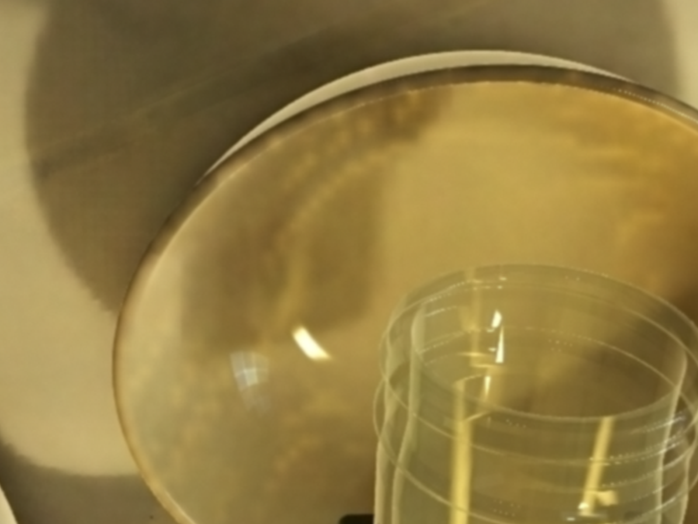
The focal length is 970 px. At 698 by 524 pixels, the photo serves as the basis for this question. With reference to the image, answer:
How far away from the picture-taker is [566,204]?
22.2 cm

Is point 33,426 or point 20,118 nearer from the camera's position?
point 20,118

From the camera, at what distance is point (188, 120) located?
0.21m

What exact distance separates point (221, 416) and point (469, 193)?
7.8 centimetres

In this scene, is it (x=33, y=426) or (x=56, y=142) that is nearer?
(x=56, y=142)

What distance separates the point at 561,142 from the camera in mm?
210

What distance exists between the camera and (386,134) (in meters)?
0.21

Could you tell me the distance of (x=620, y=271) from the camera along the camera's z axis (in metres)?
0.23

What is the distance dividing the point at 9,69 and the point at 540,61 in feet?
0.37

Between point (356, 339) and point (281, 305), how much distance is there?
22mm

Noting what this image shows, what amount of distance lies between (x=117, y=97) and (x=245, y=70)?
0.03 metres

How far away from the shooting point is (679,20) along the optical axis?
0.676ft

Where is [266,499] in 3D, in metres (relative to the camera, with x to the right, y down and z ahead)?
(-0.020, 0.057, 0.231)

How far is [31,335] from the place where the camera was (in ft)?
0.81

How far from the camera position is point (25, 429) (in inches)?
10.38

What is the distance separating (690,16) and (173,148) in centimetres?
11.4

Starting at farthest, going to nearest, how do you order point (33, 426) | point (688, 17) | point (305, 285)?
point (33, 426) → point (305, 285) → point (688, 17)

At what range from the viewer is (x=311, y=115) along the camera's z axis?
0.16 metres

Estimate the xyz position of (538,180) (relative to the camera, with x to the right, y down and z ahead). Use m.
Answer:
(0.042, -0.018, 0.218)

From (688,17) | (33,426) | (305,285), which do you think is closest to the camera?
(688,17)

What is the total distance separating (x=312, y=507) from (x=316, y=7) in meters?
0.12

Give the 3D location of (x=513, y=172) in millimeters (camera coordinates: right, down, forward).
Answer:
(37, -20, 217)

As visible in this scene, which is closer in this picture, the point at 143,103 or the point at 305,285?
the point at 143,103
